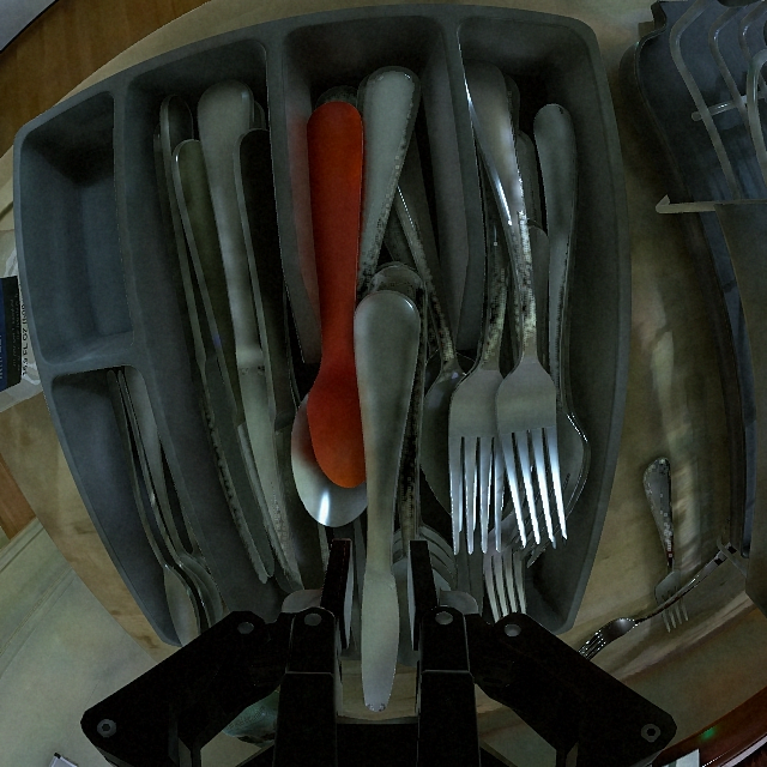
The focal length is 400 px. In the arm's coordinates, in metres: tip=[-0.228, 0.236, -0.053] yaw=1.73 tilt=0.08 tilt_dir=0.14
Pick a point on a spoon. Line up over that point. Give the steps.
Spoon: pixel (396, 86)
Where the gripper would land: (381, 526)
Error right in the picture: about 0.005 m
Error up in the picture: about 0.178 m
Picture right, in the arm's axes = (cos(yaw), sin(yaw)) = (cos(1.73), sin(1.73)) = (-0.159, 0.987)
Picture up, in the arm's axes = (-sin(yaw), cos(yaw)) = (-0.987, -0.159)
Move = error right * picture right + error up * picture up = 0.005 * (-0.159, 0.987) + 0.178 * (-0.987, -0.159) = (-0.176, -0.023) m
New position = tip + move = (-0.228, 0.236) + (-0.176, -0.023) = (-0.404, 0.213) m
Distance to move = sqrt((-0.176)^2 + (-0.023)^2) = 0.177 m
Lined up before moving (within 0.02 m)? 0.177 >= 0.02, so no
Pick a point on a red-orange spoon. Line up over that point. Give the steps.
Red-orange spoon: pixel (330, 206)
Where the gripper would land: (381, 526)
Error right in the picture: about -0.019 m
Error up in the picture: about 0.126 m
Picture right, in the arm's axes = (cos(yaw), sin(yaw)) = (cos(1.73), sin(1.73)) = (-0.159, 0.987)
Picture up, in the arm's axes = (-sin(yaw), cos(yaw)) = (-0.987, -0.159)
Move = error right * picture right + error up * picture up = -0.019 * (-0.159, 0.987) + 0.126 * (-0.987, -0.159) = (-0.121, -0.039) m
New position = tip + move = (-0.228, 0.236) + (-0.121, -0.039) = (-0.349, 0.197) m
Distance to move = sqrt((-0.121)^2 + (-0.039)^2) = 0.127 m
Lined up before moving (within 0.02 m)? 0.127 >= 0.02, so no
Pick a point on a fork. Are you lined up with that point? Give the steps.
Fork: pixel (610, 628)
Where the gripper would land: (381, 526)
Error right in the picture: about 0.190 m
Error up in the picture: about -0.163 m
Picture right, in the arm's axes = (cos(yaw), sin(yaw)) = (cos(1.73), sin(1.73)) = (-0.159, 0.987)
Picture up, in the arm's axes = (-sin(yaw), cos(yaw)) = (-0.987, -0.159)
Move = error right * picture right + error up * picture up = 0.190 * (-0.159, 0.987) + (-0.163) * (-0.987, -0.159) = (0.131, 0.213) m
New position = tip + move = (-0.228, 0.236) + (0.131, 0.213) = (-0.097, 0.449) m
Distance to move = sqrt(0.131^2 + 0.213^2) = 0.250 m
Lined up (within 0.02 m)? 0.250 >= 0.02, so no
